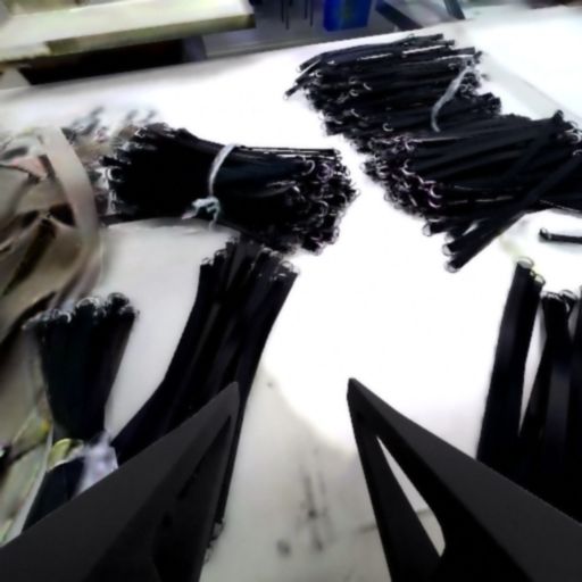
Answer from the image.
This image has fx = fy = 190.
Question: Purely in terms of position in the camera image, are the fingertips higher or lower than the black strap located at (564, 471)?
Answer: higher

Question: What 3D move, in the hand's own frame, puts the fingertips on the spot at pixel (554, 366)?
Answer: 32.7 cm to the right; 8.1 cm down; 11.9 cm forward

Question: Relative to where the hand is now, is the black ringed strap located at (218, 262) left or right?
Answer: left

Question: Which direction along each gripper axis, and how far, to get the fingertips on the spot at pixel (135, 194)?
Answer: 28.1 cm to the left; 14.1 cm up; 30.2 cm forward

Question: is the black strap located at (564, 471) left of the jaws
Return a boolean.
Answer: false

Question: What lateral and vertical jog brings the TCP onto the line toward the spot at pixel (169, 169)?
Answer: 21.6 cm to the left; 18.2 cm up

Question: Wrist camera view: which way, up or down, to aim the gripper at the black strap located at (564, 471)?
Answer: down

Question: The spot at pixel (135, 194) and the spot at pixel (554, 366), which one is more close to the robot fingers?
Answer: the spot at pixel (554, 366)

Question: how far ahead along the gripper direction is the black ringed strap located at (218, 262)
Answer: 24.3 cm

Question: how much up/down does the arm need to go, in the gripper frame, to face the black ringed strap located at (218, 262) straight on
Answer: 2.9 cm up

